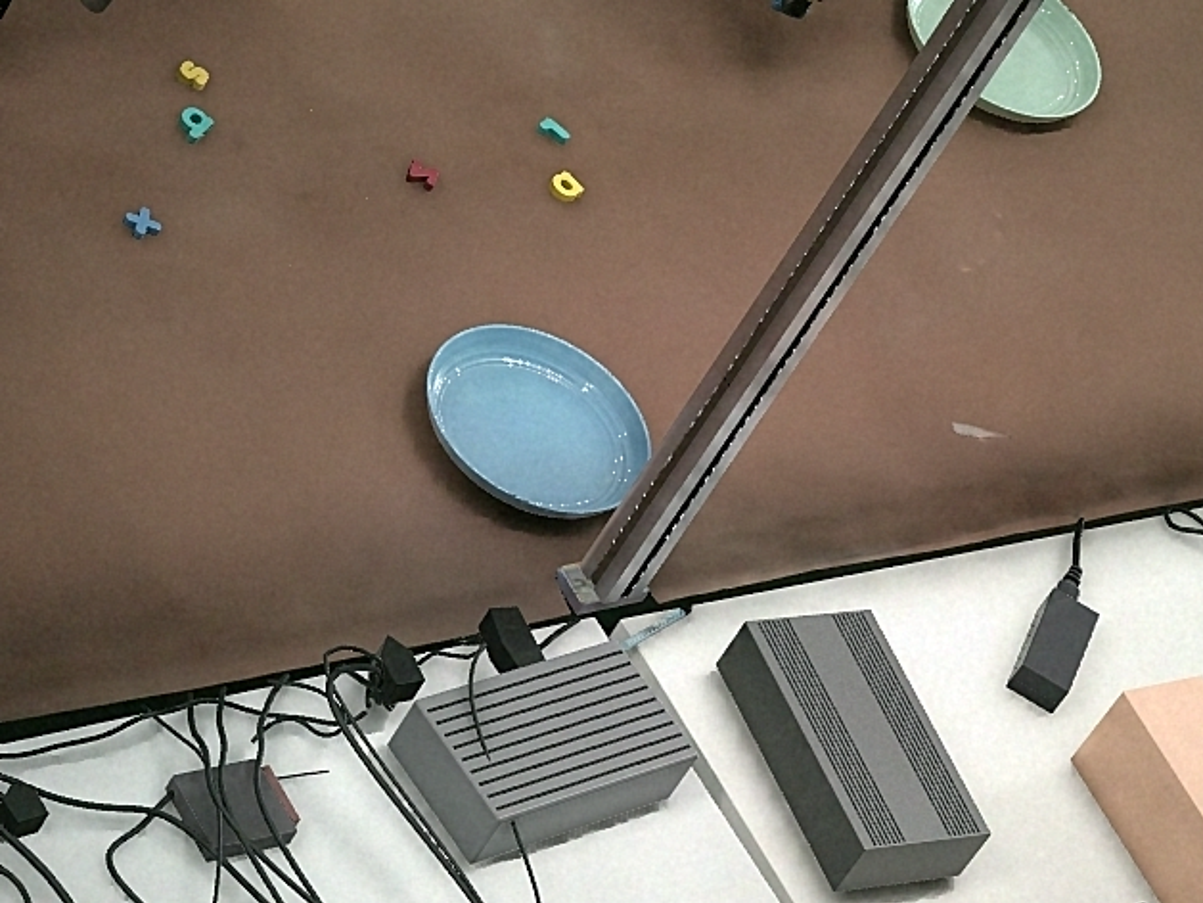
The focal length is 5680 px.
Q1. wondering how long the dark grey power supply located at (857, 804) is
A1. Around 0.24 m.

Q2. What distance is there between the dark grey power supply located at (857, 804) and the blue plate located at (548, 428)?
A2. Around 0.43 m.

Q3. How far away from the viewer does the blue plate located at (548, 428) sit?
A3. Around 4.63 m.

